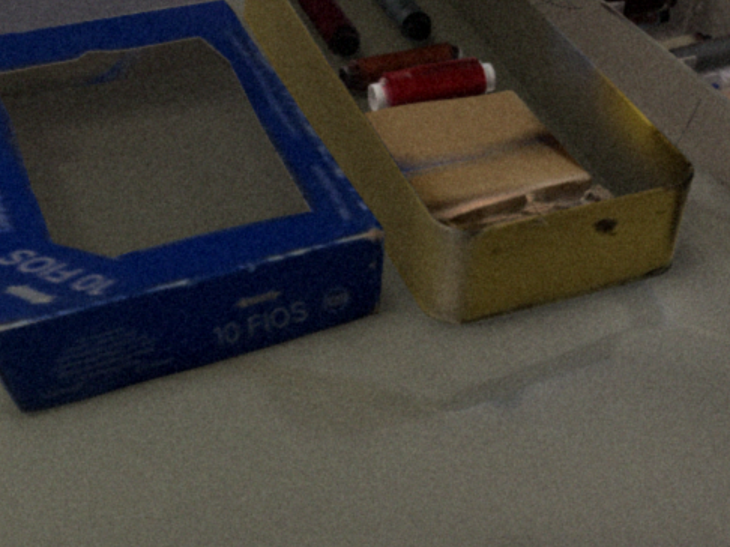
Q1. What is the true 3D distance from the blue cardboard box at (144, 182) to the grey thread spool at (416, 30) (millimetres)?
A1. 210

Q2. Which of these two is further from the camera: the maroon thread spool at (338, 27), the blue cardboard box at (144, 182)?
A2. maroon thread spool

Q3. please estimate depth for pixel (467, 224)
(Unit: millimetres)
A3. 458

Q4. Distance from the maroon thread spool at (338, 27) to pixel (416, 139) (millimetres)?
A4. 126

